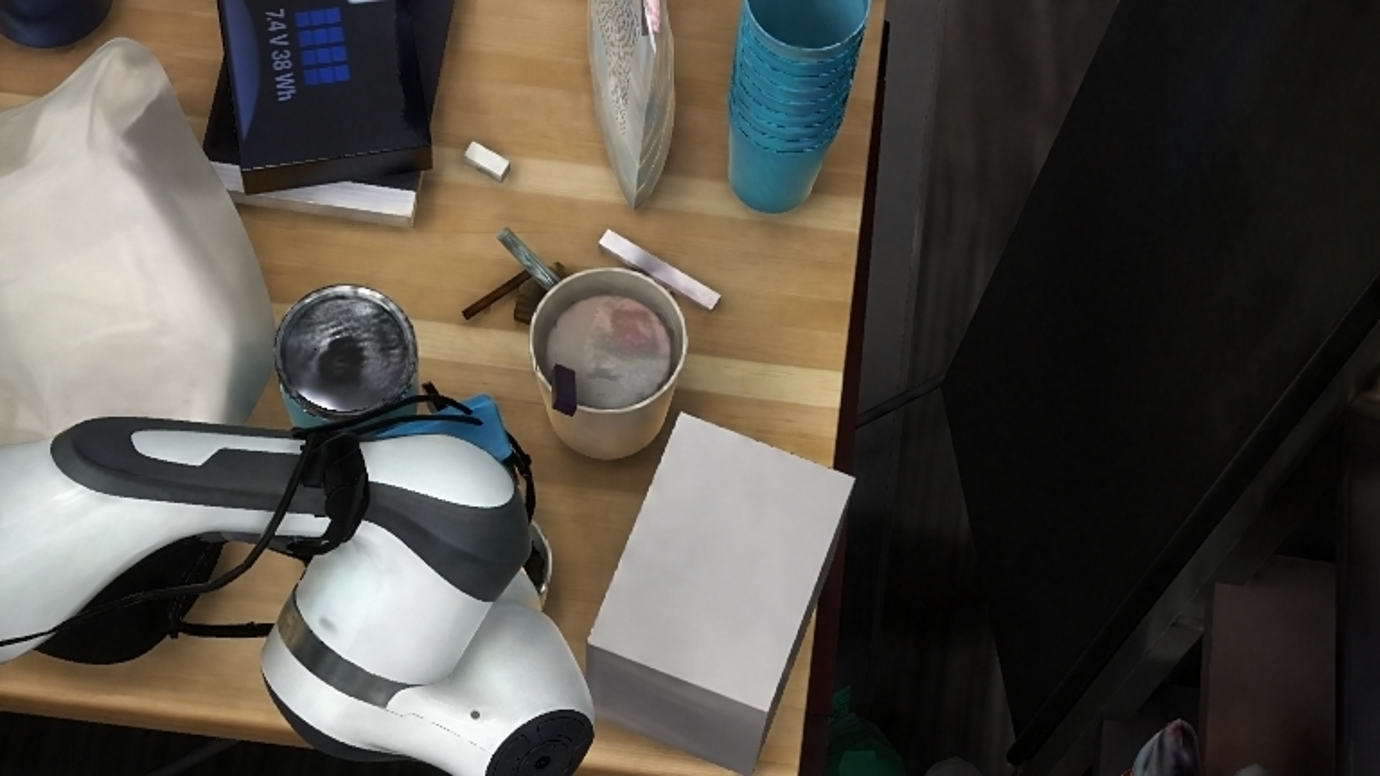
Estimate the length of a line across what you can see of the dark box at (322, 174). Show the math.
True size ≈ 12.9 cm
Edge pixels: (242, 186), (432, 160)
Size in pixels = √((432 − 242)² + (186 − 160)²) = 192 px
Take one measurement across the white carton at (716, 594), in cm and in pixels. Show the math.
True size ≈ 11.9 cm
Edge pixels: (620, 558), (806, 629)
Size in pixels = √((806 − 620)² + (629 − 558)²) = 199 px
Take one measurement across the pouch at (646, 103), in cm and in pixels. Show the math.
True size ≈ 5.7 cm
Edge pixels: (594, 105), (675, 103)
Size in pixels = √((675 − 594)² + (105 − 103)²) = 81 px
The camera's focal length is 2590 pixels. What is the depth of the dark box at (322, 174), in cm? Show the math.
Distance from the camera = focal length × true size / size in pixels = 2590 × 12.9 / 192 = 174.0 cm
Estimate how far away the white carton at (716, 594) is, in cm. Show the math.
Distance from the camera = focal length × true size / size in pixels = 2590 × 11.9 / 199 = 154.9 cm
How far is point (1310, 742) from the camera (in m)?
1.919
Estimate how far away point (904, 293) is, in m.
2.905
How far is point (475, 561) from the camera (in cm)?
132.9
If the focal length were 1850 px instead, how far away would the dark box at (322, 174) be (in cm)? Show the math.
Distance from the camera = focal length × true size / size in pixels = 1850 × 12.9 / 192 = 124.3 cm
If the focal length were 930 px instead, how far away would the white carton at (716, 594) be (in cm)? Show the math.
Distance from the camera = focal length × true size / size in pixels = 930 × 11.9 / 199 = 55.6 cm
